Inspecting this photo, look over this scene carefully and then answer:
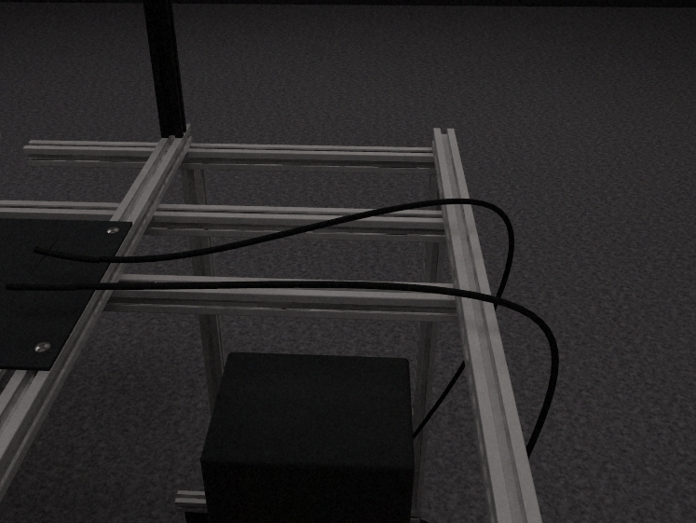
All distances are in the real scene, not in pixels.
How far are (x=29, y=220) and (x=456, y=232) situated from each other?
1.044 feet

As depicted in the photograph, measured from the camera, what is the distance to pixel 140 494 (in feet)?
3.56

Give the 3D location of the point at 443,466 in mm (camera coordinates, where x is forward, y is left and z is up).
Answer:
(1138, -147, -317)

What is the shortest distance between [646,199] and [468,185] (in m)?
0.45

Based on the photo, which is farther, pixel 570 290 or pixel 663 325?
pixel 570 290

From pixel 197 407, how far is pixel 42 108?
1.56 m

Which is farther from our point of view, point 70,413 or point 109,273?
point 70,413

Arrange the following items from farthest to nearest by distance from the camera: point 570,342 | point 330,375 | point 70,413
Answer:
1. point 570,342
2. point 70,413
3. point 330,375

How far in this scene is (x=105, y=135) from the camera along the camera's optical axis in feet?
7.18

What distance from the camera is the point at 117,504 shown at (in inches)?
42.08

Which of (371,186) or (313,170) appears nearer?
(313,170)

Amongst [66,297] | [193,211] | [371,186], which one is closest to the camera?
[66,297]

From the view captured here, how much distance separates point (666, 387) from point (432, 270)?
2.402 ft

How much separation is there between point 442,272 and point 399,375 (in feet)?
0.41

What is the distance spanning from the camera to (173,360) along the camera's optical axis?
1.33 m

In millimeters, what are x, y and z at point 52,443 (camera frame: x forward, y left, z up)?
(1165, 476, -292)

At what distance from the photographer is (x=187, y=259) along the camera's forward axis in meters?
1.62

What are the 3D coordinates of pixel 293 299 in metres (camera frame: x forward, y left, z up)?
(0.503, 0.038, -0.026)

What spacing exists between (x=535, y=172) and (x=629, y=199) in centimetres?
25.5

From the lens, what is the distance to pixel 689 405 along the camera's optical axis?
1.26 metres

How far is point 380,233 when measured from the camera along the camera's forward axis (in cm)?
59.6

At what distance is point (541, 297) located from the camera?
1511 mm

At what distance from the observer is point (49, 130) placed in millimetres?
2217
